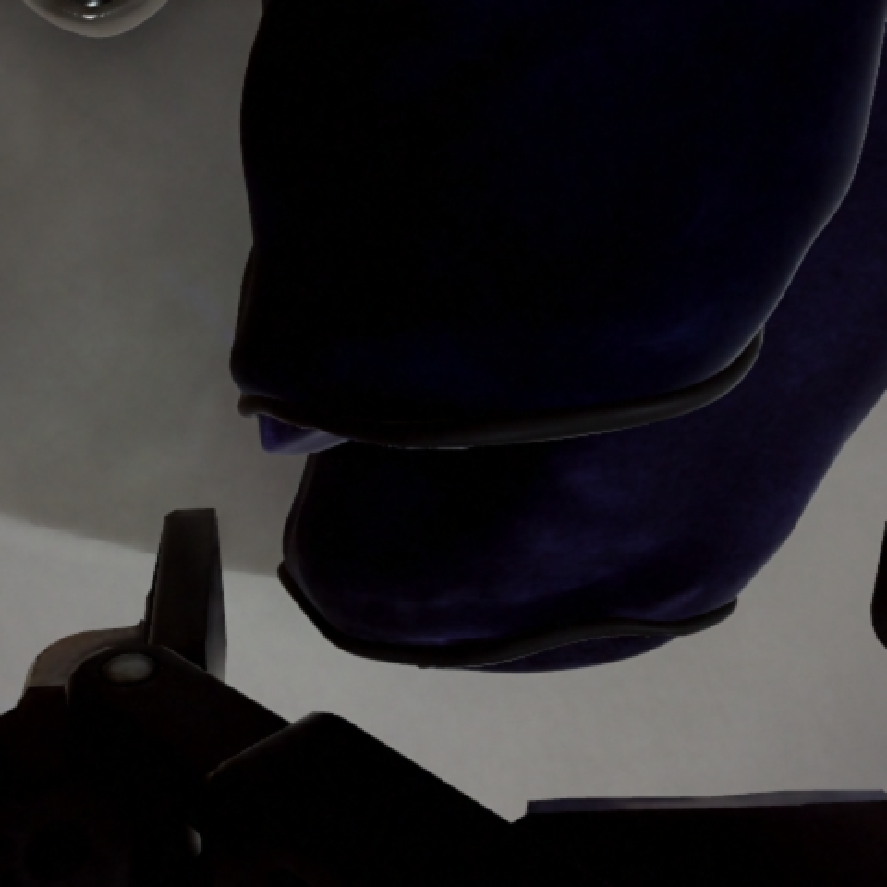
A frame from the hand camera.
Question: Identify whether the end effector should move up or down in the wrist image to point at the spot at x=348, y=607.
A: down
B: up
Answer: A

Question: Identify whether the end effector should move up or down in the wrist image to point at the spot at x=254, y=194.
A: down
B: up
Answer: B

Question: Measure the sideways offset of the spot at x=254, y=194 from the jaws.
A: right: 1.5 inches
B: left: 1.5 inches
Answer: B

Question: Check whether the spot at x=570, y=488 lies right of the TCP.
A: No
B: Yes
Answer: B

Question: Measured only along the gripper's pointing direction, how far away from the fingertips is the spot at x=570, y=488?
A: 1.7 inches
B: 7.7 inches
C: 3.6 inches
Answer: A

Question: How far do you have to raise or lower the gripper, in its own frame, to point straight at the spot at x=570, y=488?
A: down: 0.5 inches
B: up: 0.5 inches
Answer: A

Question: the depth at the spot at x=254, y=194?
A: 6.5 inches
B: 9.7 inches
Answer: A

